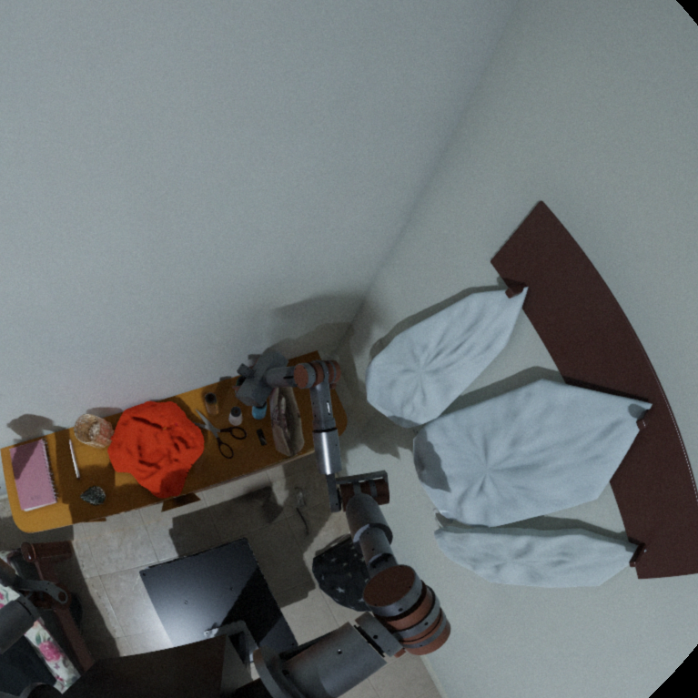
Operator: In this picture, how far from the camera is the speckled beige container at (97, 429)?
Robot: Roughly 82.8 cm.
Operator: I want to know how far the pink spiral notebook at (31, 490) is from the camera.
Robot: Roughly 65.1 cm.
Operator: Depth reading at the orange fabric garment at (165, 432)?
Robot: Roughly 85.0 cm.
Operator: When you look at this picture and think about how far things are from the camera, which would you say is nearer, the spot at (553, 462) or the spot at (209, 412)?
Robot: The spot at (553, 462).
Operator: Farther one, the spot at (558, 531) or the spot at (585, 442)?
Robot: The spot at (558, 531).
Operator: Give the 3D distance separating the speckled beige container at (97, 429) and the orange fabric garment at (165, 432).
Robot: Roughly 24.7 cm.
